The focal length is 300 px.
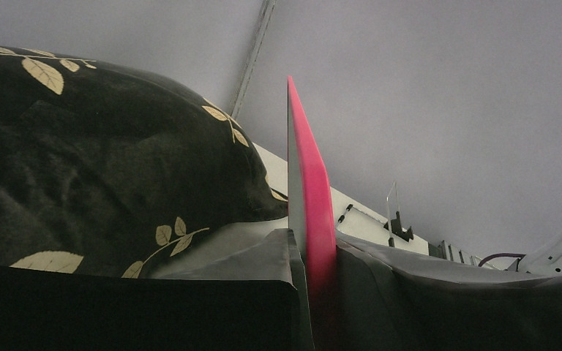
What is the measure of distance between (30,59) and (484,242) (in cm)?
98.7

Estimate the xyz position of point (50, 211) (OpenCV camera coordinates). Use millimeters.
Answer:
(-173, 27, 224)

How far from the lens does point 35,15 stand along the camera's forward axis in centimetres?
40.2

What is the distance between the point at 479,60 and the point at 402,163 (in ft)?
0.98

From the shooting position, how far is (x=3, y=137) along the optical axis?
8.69 inches

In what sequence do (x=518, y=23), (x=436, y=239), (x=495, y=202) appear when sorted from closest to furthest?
(x=518, y=23) < (x=495, y=202) < (x=436, y=239)

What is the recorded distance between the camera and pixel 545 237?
0.74 m

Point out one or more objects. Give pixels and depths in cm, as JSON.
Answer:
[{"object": "metal stand", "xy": [389, 225], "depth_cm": 59.8}]

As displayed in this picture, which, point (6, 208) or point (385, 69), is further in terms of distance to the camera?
point (385, 69)

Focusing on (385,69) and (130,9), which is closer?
(130,9)

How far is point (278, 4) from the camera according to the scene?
84.3cm

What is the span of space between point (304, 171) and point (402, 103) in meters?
0.81

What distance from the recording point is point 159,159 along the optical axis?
33.0 centimetres

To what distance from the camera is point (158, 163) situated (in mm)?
328

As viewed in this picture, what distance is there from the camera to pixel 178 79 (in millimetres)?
704

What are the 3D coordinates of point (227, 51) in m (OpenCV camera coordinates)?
(-0.146, -0.338, 0.811)

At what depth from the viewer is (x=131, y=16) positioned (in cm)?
52.1

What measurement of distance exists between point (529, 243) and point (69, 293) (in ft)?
3.27
